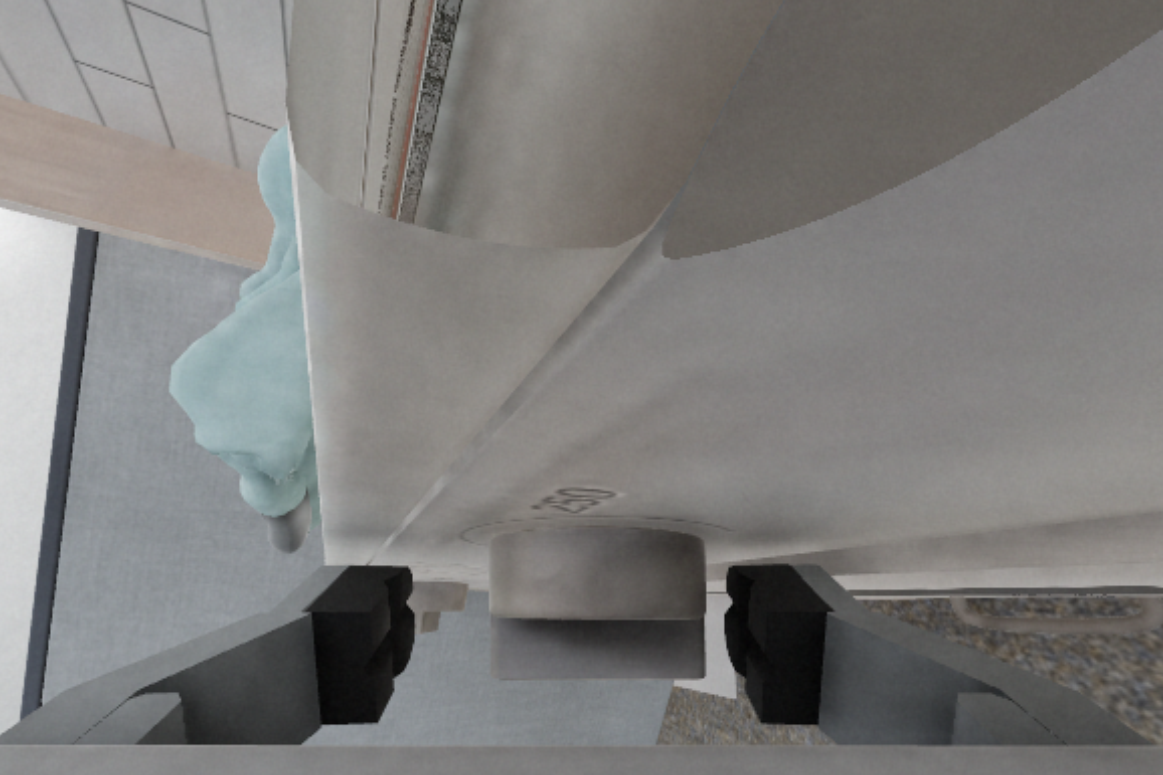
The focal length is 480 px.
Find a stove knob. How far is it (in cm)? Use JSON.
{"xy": [556, 590], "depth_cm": 6.6}
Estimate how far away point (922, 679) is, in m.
0.06
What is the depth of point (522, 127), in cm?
4.3
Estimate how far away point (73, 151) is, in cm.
28.9
